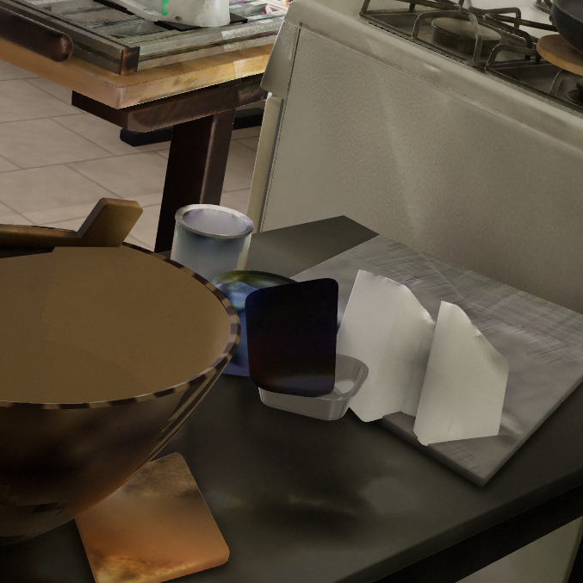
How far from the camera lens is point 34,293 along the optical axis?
109.6 centimetres

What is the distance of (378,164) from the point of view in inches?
71.08

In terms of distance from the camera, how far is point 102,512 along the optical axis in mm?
1036

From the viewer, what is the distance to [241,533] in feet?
3.470

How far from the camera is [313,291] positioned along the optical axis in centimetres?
137.8

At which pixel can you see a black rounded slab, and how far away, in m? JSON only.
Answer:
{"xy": [307, 334], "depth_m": 1.295}

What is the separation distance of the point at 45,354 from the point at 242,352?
9.70 inches

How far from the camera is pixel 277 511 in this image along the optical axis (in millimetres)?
1093

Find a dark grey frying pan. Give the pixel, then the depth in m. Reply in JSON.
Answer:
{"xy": [573, 14], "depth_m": 1.785}

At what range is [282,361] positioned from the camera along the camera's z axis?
1.245 m

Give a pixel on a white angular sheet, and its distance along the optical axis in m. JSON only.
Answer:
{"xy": [455, 382], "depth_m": 1.262}

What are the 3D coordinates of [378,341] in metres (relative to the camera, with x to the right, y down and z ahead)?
(0.079, 0.045, 1.293)

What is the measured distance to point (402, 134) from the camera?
1768 mm

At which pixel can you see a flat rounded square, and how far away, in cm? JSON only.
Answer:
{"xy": [124, 533], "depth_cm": 101.8}

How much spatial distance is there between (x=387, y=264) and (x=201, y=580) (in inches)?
24.82

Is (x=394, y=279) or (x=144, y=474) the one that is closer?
(x=144, y=474)

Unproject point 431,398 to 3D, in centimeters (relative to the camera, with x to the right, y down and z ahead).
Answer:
(12.3, 9.3, 124.3)

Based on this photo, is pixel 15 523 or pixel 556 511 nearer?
pixel 15 523

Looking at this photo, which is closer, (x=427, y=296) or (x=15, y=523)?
(x=15, y=523)

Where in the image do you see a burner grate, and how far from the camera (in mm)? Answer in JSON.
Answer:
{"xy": [433, 10], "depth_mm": 2000}

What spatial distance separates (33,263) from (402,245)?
616mm

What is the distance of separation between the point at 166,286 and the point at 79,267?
2.94 inches
